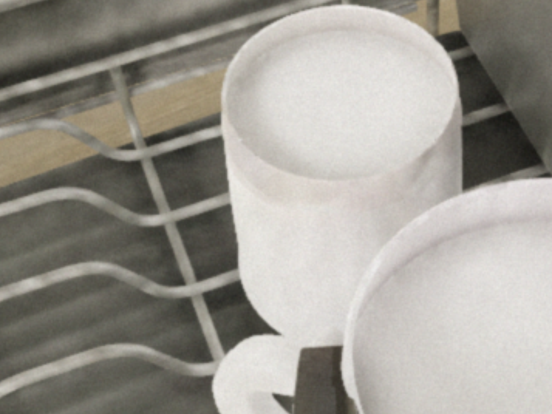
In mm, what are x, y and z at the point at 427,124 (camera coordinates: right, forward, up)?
(41, 307, 23)

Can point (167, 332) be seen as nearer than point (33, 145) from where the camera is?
Yes

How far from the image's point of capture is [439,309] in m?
0.166

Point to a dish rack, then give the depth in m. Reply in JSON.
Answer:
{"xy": [141, 11], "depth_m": 0.386}

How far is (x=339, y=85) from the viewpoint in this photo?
12.57 inches

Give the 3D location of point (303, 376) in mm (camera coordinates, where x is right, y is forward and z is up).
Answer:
(4, 151, -23)

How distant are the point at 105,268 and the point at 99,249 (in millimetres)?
61

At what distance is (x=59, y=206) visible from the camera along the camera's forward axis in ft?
1.374

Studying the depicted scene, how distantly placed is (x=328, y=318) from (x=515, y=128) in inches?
4.78

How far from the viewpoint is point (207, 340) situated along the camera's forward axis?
0.363 metres

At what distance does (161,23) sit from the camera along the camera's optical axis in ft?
1.289

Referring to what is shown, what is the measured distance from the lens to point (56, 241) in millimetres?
410

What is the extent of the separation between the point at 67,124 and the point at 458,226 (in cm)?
23.2

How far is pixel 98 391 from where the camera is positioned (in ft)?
1.226

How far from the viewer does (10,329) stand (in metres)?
0.392

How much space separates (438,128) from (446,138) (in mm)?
14
